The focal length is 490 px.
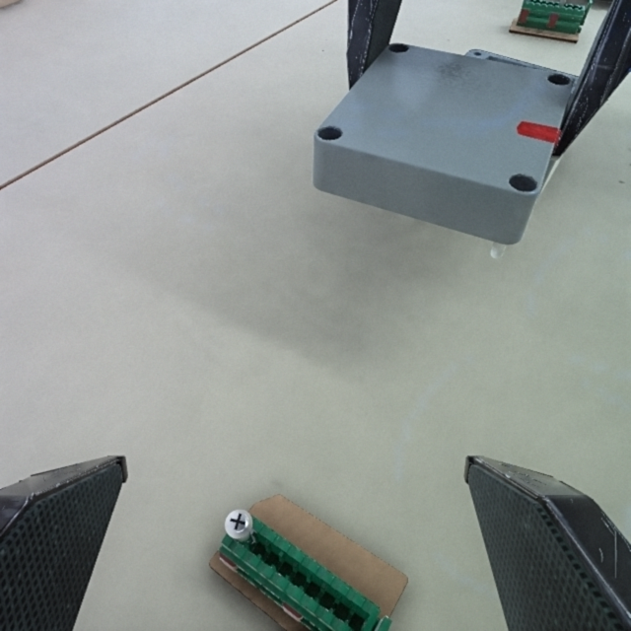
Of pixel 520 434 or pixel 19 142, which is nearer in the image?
pixel 520 434

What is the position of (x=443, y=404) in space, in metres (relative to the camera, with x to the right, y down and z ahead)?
(0.050, 0.035, 0.189)

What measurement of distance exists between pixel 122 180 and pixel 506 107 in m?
0.202

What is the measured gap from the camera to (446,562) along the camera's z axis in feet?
0.507

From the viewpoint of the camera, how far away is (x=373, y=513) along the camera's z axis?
0.163m

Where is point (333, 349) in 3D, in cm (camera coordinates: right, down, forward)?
(0.8, 1.4, 20.4)

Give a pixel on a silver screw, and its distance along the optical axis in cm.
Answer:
(242, 522), 12.9 cm

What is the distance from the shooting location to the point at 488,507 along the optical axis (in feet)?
0.285

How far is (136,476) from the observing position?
0.170 meters

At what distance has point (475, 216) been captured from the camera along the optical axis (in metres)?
0.153

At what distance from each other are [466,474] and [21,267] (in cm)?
22.2

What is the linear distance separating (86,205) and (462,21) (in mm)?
346

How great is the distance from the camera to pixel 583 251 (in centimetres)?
24.2

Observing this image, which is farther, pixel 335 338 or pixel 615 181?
pixel 615 181

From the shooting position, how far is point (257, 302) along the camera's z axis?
21.9 centimetres

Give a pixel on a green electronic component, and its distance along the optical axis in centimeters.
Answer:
(545, 20), 38.2 centimeters

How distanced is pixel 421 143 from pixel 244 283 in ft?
0.343

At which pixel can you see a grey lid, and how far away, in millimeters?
[384,138], 159 millimeters

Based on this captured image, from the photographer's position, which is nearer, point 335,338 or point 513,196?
point 513,196

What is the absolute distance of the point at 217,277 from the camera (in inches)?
8.97
